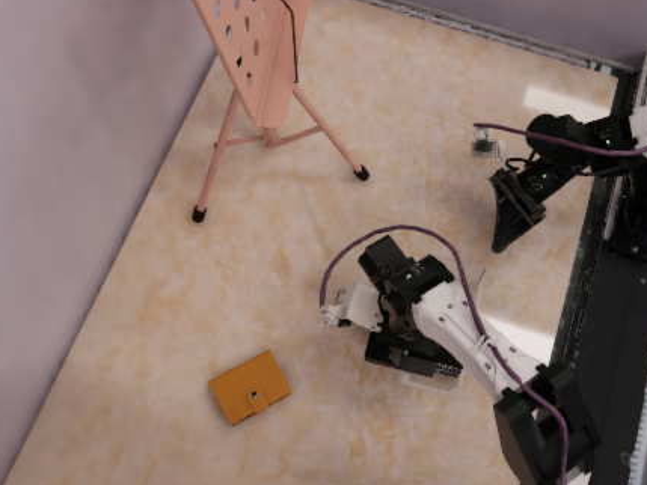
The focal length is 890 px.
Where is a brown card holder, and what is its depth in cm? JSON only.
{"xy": [234, 401], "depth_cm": 132.0}
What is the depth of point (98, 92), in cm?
119.1
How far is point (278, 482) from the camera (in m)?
1.293
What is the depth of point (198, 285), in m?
1.413
